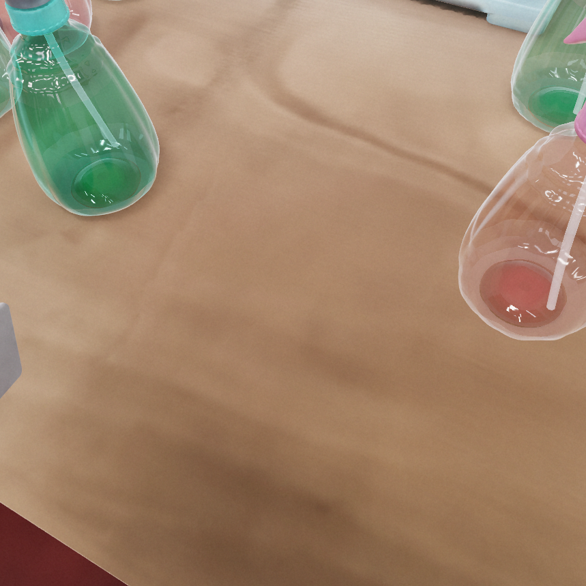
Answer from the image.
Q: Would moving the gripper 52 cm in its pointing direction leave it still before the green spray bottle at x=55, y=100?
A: no
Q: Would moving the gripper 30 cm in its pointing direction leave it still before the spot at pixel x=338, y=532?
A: no
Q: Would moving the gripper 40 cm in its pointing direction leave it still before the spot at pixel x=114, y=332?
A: no
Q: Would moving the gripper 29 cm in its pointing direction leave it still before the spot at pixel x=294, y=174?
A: yes
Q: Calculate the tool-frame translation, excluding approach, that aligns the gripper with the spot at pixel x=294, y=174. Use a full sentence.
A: To line the gripper up with the spot at pixel x=294, y=174 in its own frame, it should move 0.1 cm to the left and 4.3 cm down.
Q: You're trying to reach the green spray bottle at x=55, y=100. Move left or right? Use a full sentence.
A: Measured against the claw, the green spray bottle at x=55, y=100 lies left.
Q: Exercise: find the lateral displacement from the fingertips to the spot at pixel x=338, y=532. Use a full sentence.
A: The horizontal offset in the image from the tool tip to the spot at pixel x=338, y=532 is 2.4 cm to the right.
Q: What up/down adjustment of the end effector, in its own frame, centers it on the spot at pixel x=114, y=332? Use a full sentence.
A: The up/down move of the end effector in its own frame that lines it up with the spot at pixel x=114, y=332 is 12.2 cm down.
